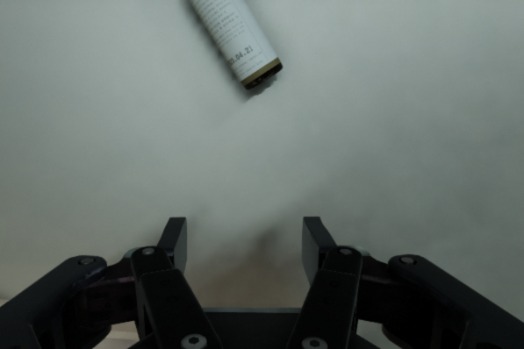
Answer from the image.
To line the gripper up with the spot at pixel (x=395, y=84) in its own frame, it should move 3 inches right and 3 inches up.
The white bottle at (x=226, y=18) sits 4 inches from the gripper's fingertips.
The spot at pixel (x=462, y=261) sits 6 inches from the gripper's fingertips.
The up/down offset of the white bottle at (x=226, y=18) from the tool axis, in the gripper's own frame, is 4 inches up.
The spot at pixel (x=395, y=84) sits 5 inches from the gripper's fingertips.
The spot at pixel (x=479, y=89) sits 6 inches from the gripper's fingertips.
